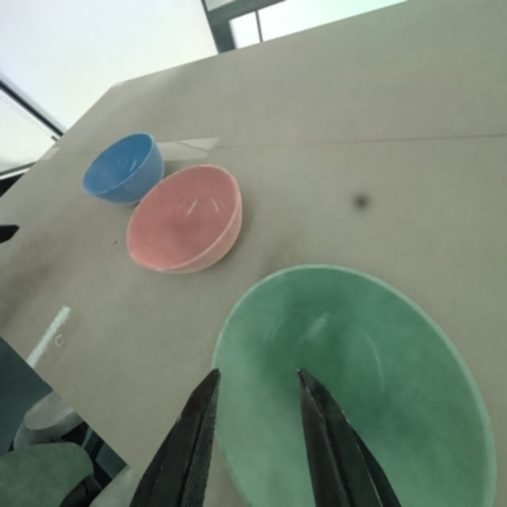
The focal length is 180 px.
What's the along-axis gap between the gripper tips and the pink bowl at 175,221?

Still 17.7 centimetres.

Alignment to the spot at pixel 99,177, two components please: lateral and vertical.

About 26.9 centimetres to the left and 11.6 centimetres up.

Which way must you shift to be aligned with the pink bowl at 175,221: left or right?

It's left for the pink bowl at 175,221.

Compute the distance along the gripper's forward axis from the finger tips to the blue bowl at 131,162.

30.3 centimetres in the pointing direction.

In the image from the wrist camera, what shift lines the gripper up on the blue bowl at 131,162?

The move is 23.2 centimetres to the left and 14.7 centimetres up.

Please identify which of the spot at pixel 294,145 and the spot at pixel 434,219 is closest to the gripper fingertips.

My pick is the spot at pixel 434,219.

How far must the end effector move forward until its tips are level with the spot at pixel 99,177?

Approx. 26.7 centimetres.

